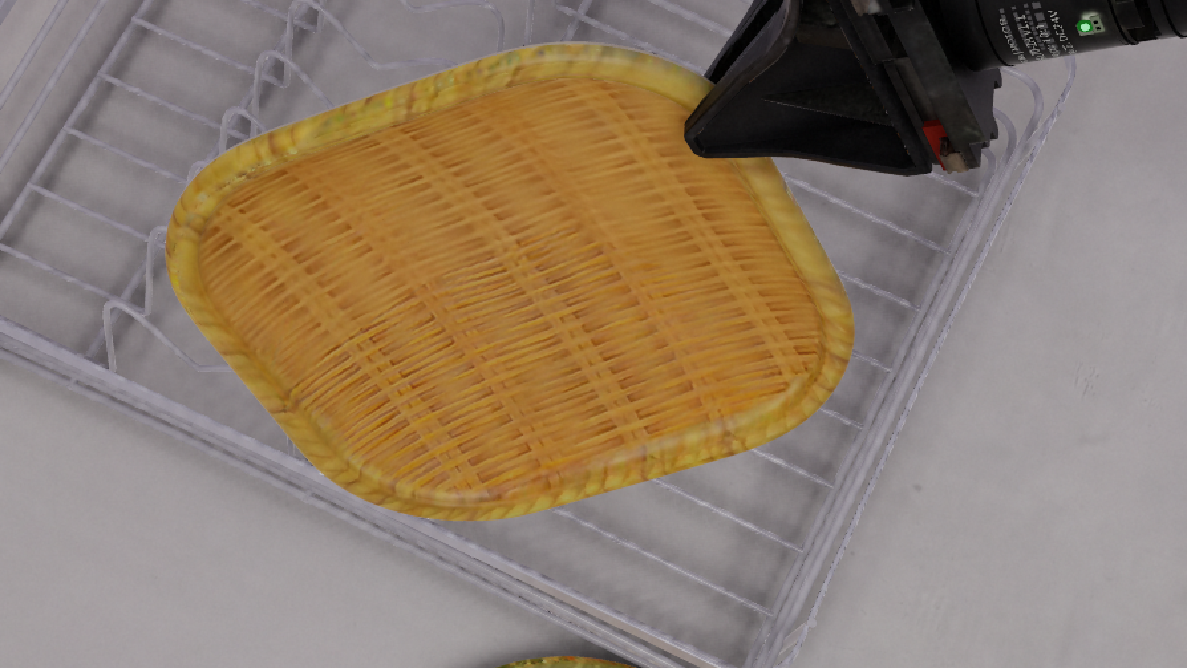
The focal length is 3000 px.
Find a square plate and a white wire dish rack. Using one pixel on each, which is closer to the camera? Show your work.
Square plate: pixel (448, 369), depth: about 104.1 cm
White wire dish rack: pixel (282, 466), depth: about 117.6 cm
Depths: 104.1 < 117.6
Answer: square plate
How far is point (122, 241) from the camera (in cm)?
130.0
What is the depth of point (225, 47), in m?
1.337
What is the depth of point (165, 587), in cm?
124.5
